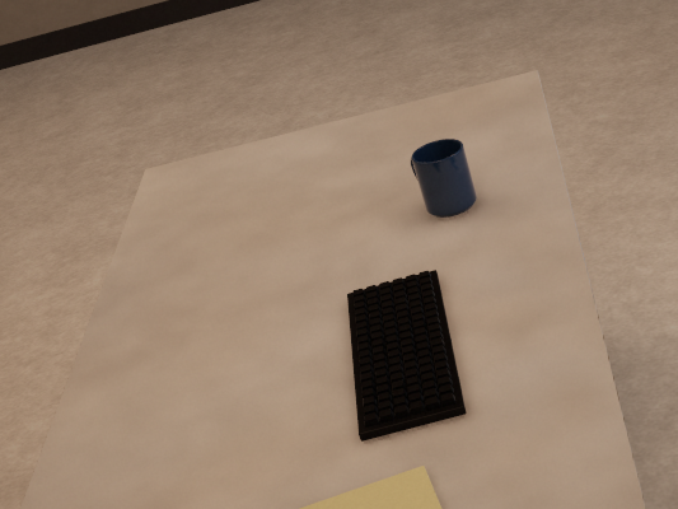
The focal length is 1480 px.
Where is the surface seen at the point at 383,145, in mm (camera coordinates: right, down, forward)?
(77, -187, 2549)

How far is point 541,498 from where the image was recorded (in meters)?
1.571

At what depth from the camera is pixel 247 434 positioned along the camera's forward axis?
1.850 metres

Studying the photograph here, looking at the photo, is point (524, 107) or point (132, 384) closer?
point (132, 384)

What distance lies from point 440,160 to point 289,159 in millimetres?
492

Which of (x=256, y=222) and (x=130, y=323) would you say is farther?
(x=256, y=222)

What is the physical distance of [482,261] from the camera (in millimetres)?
2076

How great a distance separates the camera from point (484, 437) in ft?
5.576

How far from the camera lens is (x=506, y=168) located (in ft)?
7.627

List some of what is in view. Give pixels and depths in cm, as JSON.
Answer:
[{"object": "mug", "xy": [439, 196], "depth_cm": 221.1}, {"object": "computer keyboard", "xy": [389, 364], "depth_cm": 186.2}]

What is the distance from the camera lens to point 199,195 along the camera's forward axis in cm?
258.6

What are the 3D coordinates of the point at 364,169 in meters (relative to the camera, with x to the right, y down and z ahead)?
(0.043, -0.142, 2.479)

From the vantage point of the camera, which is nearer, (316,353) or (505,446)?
(505,446)

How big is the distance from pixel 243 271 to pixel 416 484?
2.304ft

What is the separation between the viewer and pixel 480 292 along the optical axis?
78.78 inches

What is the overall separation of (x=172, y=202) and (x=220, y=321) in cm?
50.0

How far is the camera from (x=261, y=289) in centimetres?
219.5

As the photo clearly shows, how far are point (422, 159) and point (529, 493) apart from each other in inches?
30.85
